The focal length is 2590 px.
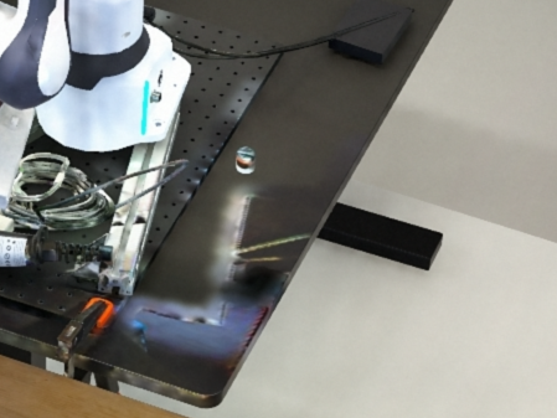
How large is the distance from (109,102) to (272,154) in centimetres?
25.4

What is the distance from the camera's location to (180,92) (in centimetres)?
323.9

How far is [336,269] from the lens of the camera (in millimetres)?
4176

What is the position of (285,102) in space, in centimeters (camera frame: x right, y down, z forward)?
(1.0, -13.8, 335.7)

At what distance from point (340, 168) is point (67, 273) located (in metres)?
0.41

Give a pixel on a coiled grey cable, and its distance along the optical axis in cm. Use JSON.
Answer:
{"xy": [57, 174], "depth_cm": 318.7}

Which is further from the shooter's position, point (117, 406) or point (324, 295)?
point (324, 295)

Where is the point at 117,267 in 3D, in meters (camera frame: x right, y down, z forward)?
(-0.189, 0.068, 3.033)

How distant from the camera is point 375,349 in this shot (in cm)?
404.6

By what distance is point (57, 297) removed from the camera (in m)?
3.03

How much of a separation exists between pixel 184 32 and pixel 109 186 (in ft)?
1.09

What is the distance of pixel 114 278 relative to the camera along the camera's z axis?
3.02 m

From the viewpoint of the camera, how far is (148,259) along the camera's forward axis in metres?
3.09

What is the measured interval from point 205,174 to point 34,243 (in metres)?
0.30

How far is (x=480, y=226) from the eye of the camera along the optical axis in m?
4.28

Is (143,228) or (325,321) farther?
(325,321)

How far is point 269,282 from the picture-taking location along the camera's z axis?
10.151ft
